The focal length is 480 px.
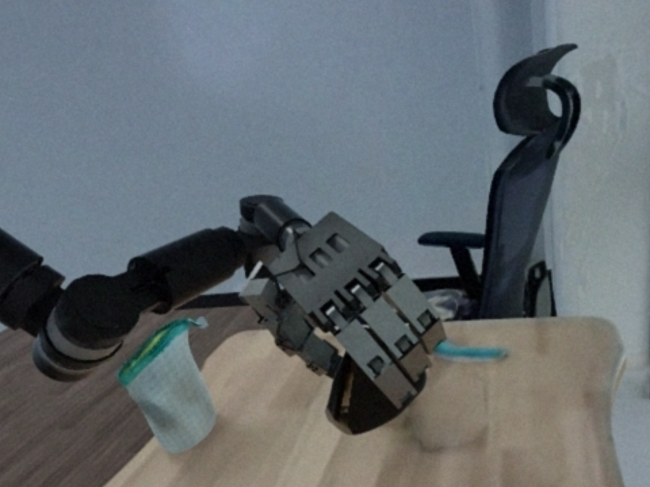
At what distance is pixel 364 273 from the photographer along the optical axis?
46.4 cm

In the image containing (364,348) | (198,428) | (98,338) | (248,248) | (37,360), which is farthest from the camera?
(198,428)

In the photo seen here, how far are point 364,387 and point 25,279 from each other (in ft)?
1.19

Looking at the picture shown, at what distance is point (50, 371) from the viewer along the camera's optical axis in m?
0.55

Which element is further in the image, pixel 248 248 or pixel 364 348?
pixel 248 248

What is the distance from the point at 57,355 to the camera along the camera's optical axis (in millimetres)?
519

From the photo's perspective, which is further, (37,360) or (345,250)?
(37,360)

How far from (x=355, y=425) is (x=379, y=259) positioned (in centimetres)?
18.8

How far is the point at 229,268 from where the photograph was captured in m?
0.62

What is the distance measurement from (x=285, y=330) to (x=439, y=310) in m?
1.04

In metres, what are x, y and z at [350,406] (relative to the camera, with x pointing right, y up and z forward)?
(0.027, -0.174, 0.500)

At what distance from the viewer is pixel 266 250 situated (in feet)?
2.31

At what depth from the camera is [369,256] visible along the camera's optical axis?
0.48m

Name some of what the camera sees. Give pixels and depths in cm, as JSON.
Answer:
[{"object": "blue wavy rod", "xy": [470, 353], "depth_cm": 80.8}, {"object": "light blue pouch", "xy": [175, 382], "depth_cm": 73.7}]

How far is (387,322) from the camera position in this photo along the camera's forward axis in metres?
0.45

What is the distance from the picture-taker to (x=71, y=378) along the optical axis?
565 millimetres

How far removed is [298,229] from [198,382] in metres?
0.36

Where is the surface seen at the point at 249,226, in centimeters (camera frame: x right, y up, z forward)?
(-10.4, 2.3, 69.4)
